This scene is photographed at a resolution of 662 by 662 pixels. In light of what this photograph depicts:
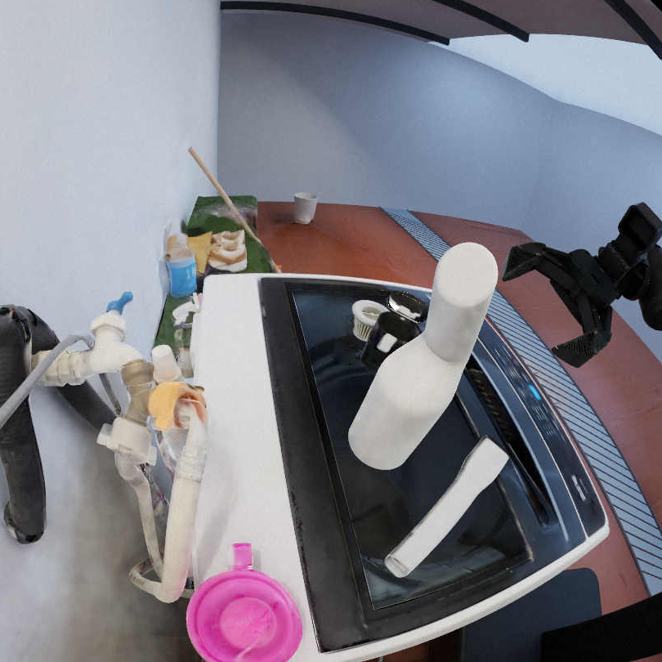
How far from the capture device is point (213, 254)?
1147mm

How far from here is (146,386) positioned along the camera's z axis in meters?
0.246

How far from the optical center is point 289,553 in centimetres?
25.6

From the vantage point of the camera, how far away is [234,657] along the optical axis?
0.544 feet

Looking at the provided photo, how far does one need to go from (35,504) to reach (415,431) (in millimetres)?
357

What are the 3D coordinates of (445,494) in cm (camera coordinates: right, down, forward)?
(12.7, 17.3, 32.8)

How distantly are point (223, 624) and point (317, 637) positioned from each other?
0.078 meters

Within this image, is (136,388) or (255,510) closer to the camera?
(136,388)

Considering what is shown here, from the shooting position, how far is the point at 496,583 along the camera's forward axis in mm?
256

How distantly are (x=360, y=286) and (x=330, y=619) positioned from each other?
0.526m

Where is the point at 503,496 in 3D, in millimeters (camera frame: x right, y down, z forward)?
(217, 198, 352)

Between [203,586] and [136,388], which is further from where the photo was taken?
[136,388]

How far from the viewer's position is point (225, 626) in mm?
191

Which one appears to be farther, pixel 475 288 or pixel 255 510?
pixel 255 510

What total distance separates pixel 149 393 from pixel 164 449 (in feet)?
0.669

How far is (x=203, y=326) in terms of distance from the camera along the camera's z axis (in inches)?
18.28

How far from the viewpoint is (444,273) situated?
0.800 feet
